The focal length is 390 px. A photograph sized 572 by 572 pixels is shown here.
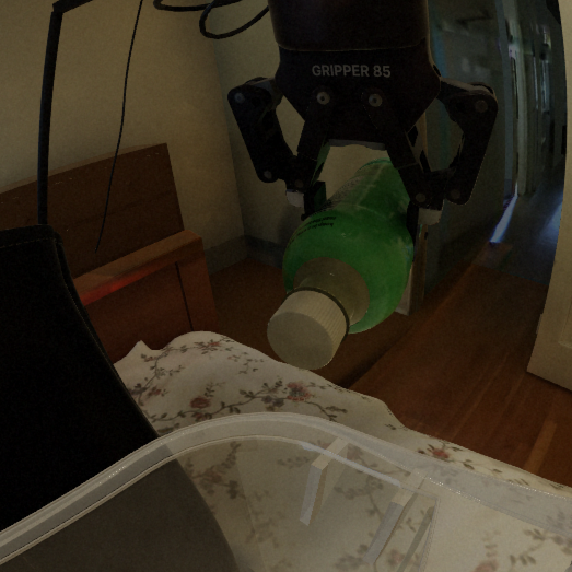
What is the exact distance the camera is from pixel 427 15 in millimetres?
135

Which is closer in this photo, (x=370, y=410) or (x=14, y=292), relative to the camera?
(x=14, y=292)

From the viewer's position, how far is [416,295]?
6.412ft

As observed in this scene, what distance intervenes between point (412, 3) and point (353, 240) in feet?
0.35

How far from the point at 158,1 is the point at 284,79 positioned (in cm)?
10.8

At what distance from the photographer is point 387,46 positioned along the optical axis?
133 millimetres

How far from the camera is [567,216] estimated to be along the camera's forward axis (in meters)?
1.13

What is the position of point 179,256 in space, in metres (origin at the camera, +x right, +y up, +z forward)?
(-0.163, 0.046, 0.580)

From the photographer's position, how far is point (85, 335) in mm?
196

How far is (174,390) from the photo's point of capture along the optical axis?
0.46m

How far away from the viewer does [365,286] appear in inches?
6.83

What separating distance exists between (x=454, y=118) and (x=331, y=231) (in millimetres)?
79

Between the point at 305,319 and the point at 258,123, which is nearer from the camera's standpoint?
the point at 305,319

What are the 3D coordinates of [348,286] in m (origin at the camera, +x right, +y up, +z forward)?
(0.028, 0.000, 0.170)

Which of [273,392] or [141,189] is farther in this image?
[141,189]

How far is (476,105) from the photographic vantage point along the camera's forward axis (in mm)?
145

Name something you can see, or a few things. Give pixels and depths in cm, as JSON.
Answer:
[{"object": "green bottle", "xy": [334, 245], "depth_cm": 17.4}]

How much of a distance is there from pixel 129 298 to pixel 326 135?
450 mm
